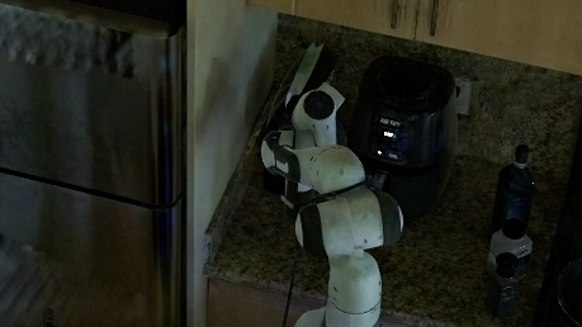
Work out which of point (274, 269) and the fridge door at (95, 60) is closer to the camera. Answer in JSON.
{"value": "fridge door at (95, 60)"}

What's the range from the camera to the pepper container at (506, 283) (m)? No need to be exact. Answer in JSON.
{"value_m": 4.0}

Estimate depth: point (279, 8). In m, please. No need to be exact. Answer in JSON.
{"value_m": 4.0}

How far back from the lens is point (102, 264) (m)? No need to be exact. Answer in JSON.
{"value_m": 4.0}

